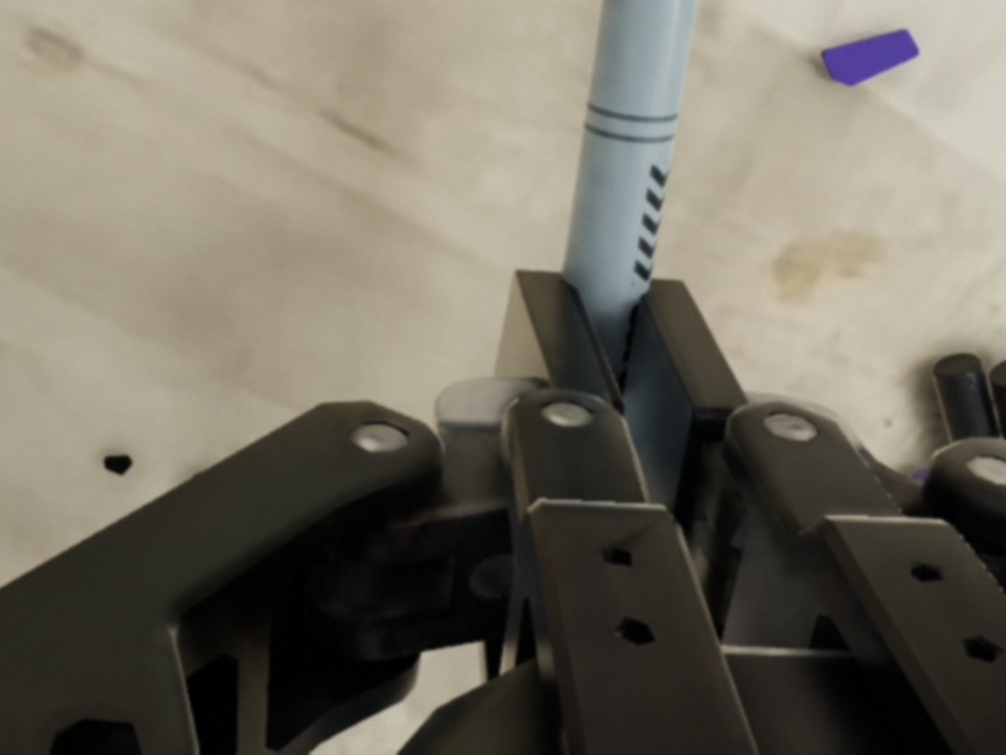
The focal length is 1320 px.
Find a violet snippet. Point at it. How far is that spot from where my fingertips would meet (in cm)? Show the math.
Where the fingertips would meet: pixel (589, 346), depth ≈ 17.2 cm
Violet snippet: pixel (879, 55), depth ≈ 19.6 cm
Forward = object depth - fingertip depth = 19.6 - 17.2 = 2.4 cm
Right of the fingertips ≈ 4.6 cm
Down from the fingertips ≈ -4.4 cm
Straight-line distance = sqrt(forward^2 + right^2 + down^2) = sqrt(2.4^2 + 4.6^2 + (-4.4)^2) = 6.8 cm
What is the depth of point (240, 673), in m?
0.104
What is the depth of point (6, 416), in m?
0.219
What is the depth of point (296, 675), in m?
0.123
